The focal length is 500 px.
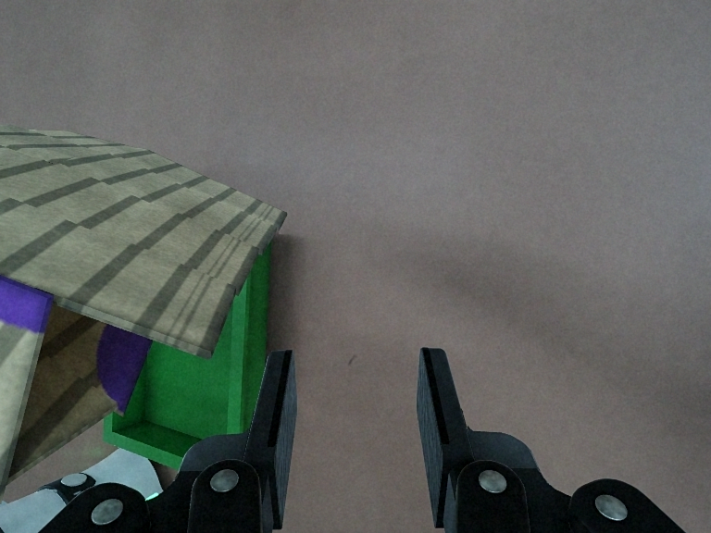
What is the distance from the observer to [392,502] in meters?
0.66

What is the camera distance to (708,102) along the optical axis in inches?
19.23

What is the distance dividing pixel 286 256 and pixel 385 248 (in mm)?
159

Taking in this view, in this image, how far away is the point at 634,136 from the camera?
51.9 cm

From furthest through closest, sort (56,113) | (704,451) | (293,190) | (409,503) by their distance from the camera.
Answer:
(56,113) > (293,190) > (409,503) > (704,451)

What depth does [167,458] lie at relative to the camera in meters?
0.76

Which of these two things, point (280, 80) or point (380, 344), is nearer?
point (380, 344)

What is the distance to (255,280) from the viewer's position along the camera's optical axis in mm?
715

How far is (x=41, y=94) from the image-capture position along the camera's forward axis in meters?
1.00

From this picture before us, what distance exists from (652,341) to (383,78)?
44.1 cm

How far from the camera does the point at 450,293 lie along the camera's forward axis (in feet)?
2.02

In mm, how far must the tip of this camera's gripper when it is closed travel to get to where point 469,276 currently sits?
489

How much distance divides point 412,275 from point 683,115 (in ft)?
1.09

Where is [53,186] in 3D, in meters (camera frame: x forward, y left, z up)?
(0.273, 0.165, 0.044)

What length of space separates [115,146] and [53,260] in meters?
0.24

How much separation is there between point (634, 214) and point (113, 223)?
1.614 ft

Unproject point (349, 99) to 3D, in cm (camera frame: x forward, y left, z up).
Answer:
(67.4, 0.8, 22.5)

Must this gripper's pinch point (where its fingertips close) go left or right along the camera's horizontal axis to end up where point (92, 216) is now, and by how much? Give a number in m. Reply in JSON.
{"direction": "left", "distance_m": 0.139}

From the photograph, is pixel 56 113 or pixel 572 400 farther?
pixel 56 113

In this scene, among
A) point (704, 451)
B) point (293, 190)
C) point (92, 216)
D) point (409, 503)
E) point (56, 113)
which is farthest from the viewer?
point (56, 113)

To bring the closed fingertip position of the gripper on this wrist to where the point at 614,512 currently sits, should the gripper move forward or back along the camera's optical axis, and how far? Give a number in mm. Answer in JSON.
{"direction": "back", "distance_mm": 54}

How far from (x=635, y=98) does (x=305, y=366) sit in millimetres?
523

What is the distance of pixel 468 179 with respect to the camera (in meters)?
0.60

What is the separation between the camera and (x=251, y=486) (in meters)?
0.09

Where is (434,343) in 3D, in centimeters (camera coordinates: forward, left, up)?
(62.7, -9.9, -9.7)

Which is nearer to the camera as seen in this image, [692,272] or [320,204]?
[692,272]

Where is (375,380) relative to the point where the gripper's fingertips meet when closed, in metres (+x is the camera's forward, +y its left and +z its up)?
(0.532, -0.026, -0.123)
